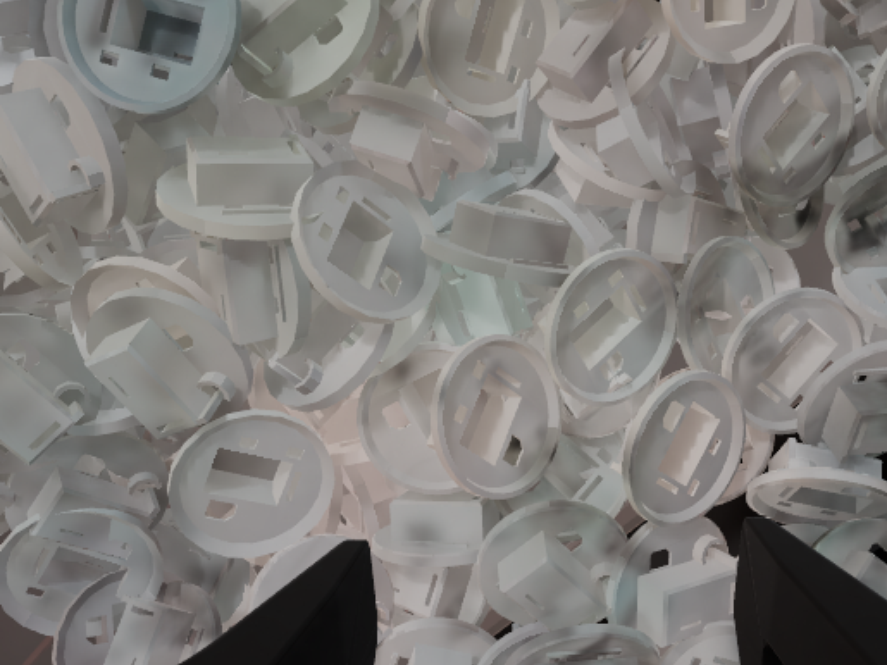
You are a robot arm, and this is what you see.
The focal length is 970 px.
In image space, the end effector points at the spot at pixel (620, 18) after moving up.
To reach the spot at pixel (800, 453), the hand has to go right.
For alignment with the spot at pixel (183, 559), the direction of travel is left.
